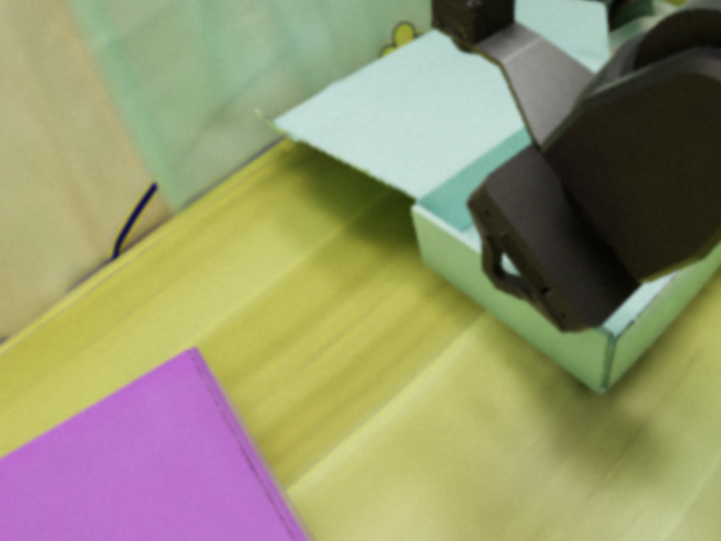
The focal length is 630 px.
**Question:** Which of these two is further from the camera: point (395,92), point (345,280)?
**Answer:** point (395,92)

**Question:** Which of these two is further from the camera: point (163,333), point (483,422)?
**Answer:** point (163,333)

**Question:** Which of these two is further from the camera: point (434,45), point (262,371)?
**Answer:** point (434,45)

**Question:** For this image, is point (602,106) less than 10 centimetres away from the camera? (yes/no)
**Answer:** no

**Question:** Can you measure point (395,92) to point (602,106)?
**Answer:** approx. 37.8 centimetres

